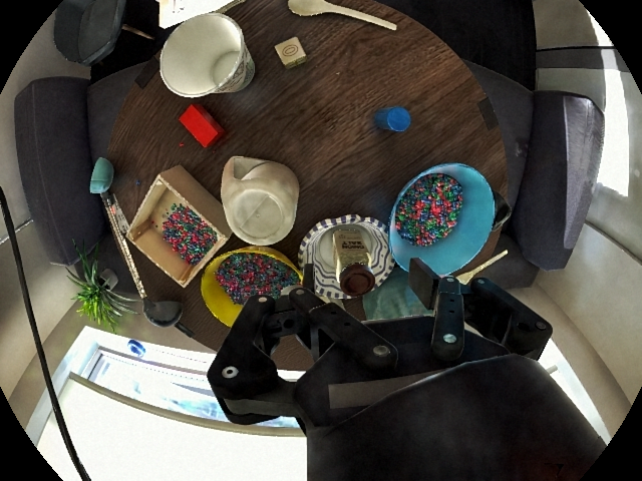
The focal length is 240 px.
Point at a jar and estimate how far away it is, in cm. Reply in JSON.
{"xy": [352, 241], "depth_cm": 33.7}
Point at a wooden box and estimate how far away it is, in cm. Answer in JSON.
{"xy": [180, 207], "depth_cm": 33.8}
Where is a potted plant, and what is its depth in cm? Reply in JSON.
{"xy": [101, 279], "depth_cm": 85.8}
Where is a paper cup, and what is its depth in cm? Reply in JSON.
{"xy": [199, 57], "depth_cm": 20.5}
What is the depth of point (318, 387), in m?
0.065
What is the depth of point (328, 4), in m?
0.207
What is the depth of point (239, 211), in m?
0.245
